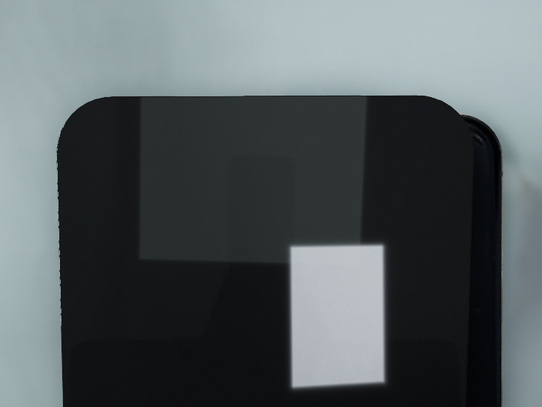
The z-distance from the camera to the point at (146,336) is 9.0 cm.
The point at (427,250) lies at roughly 9.1 cm from the camera.
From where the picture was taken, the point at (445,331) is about 9.1 cm away.
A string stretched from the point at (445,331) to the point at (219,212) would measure 4.6 cm.
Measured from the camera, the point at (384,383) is 9.1 cm away.
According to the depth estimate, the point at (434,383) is 9.1 cm from the camera.
